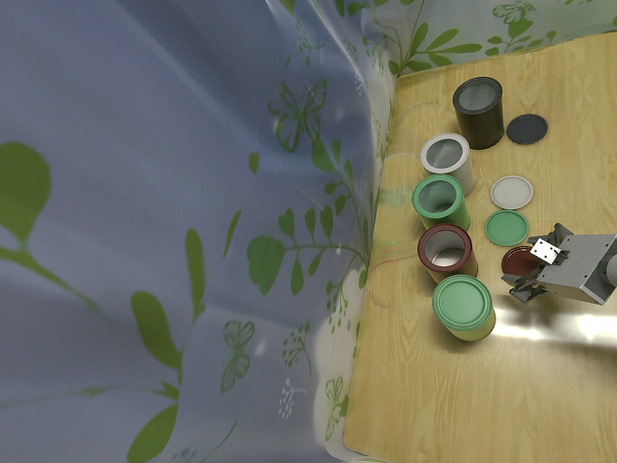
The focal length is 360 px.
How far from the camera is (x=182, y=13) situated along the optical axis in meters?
0.377

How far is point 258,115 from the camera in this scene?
504 millimetres

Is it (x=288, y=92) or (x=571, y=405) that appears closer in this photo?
(x=288, y=92)

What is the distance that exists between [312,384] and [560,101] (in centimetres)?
85.1

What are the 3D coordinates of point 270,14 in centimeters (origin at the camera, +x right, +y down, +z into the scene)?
(-4.9, -28.2, 47.4)

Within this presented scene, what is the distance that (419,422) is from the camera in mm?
727

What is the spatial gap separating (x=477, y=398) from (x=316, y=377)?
32.0 centimetres

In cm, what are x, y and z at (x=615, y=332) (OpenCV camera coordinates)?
(55.5, 18.2, 63.1)

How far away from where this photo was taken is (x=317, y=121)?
2.086ft

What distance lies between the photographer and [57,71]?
0.288m

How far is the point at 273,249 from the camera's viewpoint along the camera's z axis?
521 millimetres

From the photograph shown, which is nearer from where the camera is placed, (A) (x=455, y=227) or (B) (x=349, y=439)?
(A) (x=455, y=227)

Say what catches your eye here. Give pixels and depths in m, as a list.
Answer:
- black jar [486,96]: 0.850 m
- dark red jar [448,256]: 0.821 m
- black lid [525,128]: 0.849 m
- white lid [505,189]: 0.817 m
- green jar [484,327]: 0.646 m
- green lid [466,312]: 0.635 m

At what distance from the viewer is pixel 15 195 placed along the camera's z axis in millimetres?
266

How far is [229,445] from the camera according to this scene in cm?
46.3

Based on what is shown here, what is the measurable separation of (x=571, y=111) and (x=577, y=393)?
2.007 feet

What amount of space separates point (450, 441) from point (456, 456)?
2.5 cm

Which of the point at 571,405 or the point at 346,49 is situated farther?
the point at 346,49
